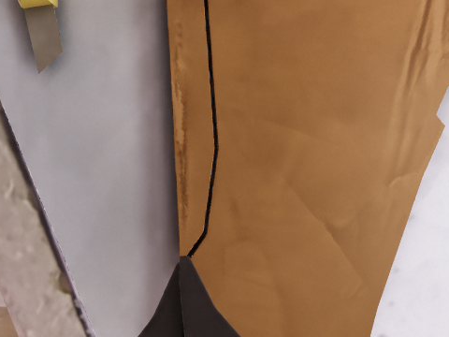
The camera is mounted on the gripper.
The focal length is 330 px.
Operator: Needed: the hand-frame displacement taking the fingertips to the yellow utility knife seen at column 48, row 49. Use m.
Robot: Left: 0.068 metres, up: 0.061 metres, forward: 0.095 metres.
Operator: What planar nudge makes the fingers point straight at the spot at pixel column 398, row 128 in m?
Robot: Right: 0.116 metres, up: 0.022 metres.
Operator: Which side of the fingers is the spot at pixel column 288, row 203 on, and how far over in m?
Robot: Right: 0.059 metres.
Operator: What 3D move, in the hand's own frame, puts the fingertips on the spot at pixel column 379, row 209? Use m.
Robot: Right: 0.111 metres, down: 0.021 metres, forward: 0.066 metres.
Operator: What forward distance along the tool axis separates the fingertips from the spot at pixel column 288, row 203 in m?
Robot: Approx. 0.067 metres.
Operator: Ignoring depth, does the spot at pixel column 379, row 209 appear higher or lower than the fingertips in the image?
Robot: Higher.
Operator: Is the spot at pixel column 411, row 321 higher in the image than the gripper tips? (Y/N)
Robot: N.
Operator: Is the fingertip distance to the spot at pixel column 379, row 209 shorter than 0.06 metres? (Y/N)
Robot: N.
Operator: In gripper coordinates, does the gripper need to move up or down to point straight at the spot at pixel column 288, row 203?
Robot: Down.
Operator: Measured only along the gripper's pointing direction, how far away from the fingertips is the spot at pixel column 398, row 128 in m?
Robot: Approx. 0.079 metres.
